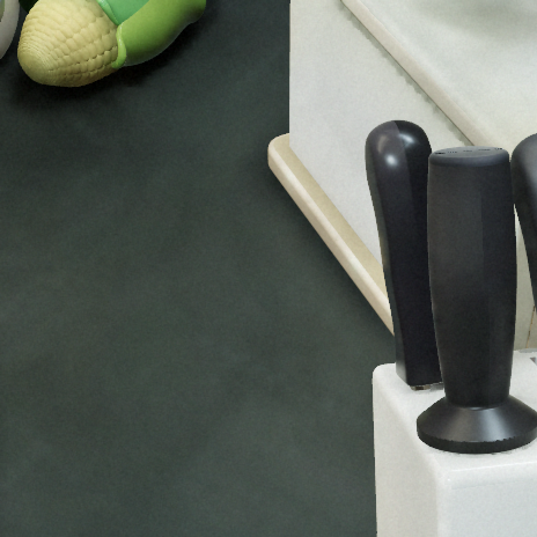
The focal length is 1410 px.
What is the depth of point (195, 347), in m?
0.45
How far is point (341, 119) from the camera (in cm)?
45.0
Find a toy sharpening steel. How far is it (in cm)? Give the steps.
Position in the image: (482, 248)
Endpoints: (477, 145), (477, 454)
Size in pixels = 454 - 145 = 309 px
True size ≈ 5.5 cm
Depth = focal length * true size / size in pixels = 1410 * 5.5 / 309 = 25.1 cm
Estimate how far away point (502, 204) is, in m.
0.25
